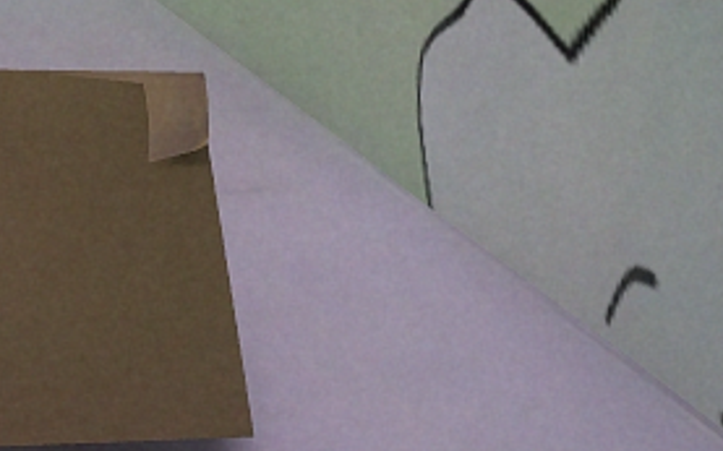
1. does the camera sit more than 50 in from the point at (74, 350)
No.
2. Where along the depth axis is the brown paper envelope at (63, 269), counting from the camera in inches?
21.7 in.
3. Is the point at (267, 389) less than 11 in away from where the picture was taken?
No.
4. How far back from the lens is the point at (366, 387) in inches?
25.0 in.
